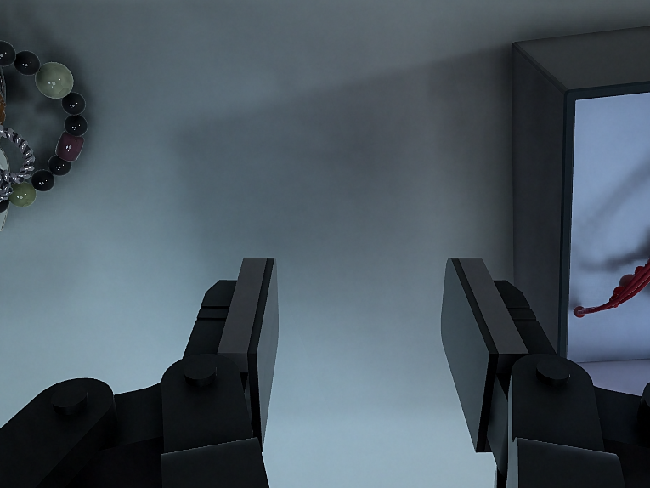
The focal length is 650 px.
Query: How big is the depth gap between the red cord bracelet at pixel (626, 280) and point (583, 72) (inches)? No need to be exact. Tell me briefly.
Result: It's 2 in farther away.
Query: Work out whether point (405, 3) or point (197, 409) is the more distant one. Tell me briefly.
Result: Looks like point (405, 3).
Query: Can you estimate how far the red cord bracelet at pixel (626, 280) is from point (197, 409) (inches)? No need to be exact. Tell me briefly.
Result: Straight line: 6 in.
